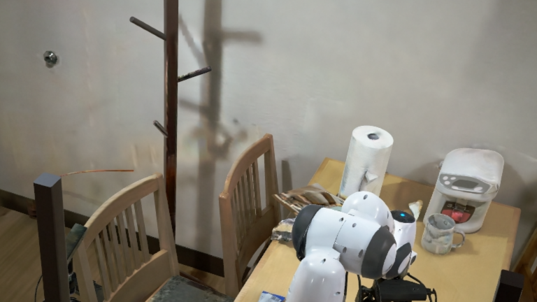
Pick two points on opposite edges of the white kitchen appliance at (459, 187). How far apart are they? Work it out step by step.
Actual size: about 19.8 cm
Endpoints: (436, 181), (493, 198)
Size in pixels = sqrt((493 - 436)^2 + (198 - 181)^2) = 59 px
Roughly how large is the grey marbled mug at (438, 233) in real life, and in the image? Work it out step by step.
Actual size: about 13.6 cm
Endpoints: (424, 230), (464, 241)
Size in pixels = sqrt((464 - 424)^2 + (241 - 230)^2) = 41 px
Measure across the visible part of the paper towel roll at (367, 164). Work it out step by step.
Actual size: about 13.9 cm
Endpoints: (346, 160), (385, 169)
Size in pixels = sqrt((385 - 346)^2 + (169 - 160)^2) = 40 px
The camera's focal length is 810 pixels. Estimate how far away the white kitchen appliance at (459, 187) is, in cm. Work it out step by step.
Distance from the camera = focal length * actual size / size in pixels = 810 * 19.8 / 59 = 271.8 cm
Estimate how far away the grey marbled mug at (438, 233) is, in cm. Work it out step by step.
Distance from the camera = focal length * actual size / size in pixels = 810 * 13.6 / 41 = 268.7 cm
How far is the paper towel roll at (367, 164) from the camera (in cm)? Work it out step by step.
Distance from the camera = focal length * actual size / size in pixels = 810 * 13.9 / 40 = 281.5 cm
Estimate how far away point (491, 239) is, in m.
2.79
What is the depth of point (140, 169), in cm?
355.8
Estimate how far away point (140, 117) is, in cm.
341.7
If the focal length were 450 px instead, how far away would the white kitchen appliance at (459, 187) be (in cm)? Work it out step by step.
Distance from the camera = focal length * actual size / size in pixels = 450 * 19.8 / 59 = 151.0 cm
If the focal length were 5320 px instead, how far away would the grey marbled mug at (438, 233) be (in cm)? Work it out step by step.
Distance from the camera = focal length * actual size / size in pixels = 5320 * 13.6 / 41 = 1764.7 cm
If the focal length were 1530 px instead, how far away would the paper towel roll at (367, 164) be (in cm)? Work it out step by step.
Distance from the camera = focal length * actual size / size in pixels = 1530 * 13.9 / 40 = 531.7 cm
